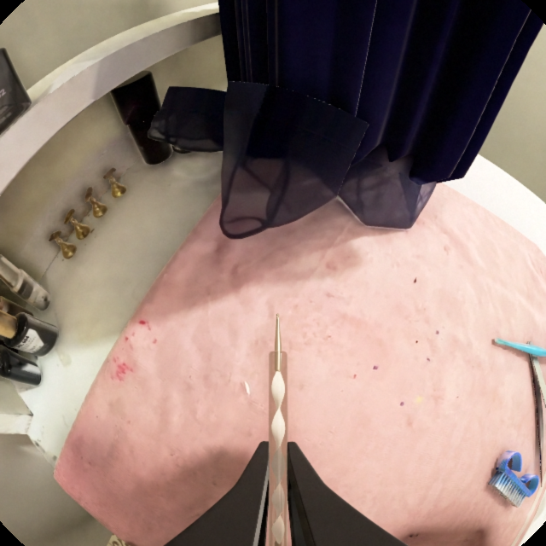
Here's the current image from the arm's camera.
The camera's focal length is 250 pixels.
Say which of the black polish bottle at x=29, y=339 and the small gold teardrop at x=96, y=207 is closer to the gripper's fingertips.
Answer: Closest is the black polish bottle.
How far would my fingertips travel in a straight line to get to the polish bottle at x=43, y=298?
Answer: roughly 7.7 inches
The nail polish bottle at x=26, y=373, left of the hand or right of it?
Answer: Easy: left.
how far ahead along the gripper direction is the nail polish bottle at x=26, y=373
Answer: That'd be 0.9 inches.
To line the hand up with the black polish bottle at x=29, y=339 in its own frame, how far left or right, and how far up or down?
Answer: Aligning the claw with the black polish bottle at x=29, y=339 in the tool frame takes 6.5 inches to the left and 0.9 inches up.
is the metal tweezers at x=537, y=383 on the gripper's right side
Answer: Yep.
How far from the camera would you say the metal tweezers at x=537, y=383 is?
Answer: Looks like 4.3 inches.
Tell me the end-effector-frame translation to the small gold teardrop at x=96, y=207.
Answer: The hand-frame displacement from the fingertips to the small gold teardrop at x=96, y=207 is 6.0 inches to the left, 4.5 inches up and 4.2 inches forward.
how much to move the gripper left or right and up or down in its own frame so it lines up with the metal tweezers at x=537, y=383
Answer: You'd move 8.1 inches to the right and 0.8 inches down.
